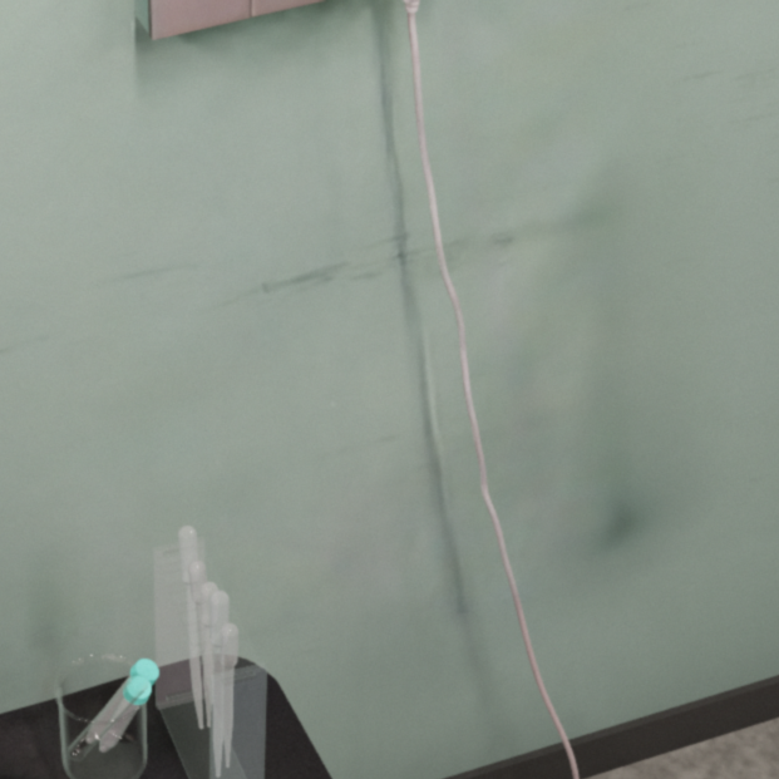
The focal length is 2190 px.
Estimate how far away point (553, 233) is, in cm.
214.2
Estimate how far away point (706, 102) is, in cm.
210.0
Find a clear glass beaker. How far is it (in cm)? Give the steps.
Position in the image: (118, 740)
Opposite edges: (60, 728), (146, 717)
Apparent span = sqrt((146 - 60)^2 + (728 - 717)^2) = 87 px
True span: about 7.1 cm
Depth = focal length * true span / apparent span = 2190 * 7.1 / 87 = 178.7 cm
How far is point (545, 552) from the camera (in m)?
2.464
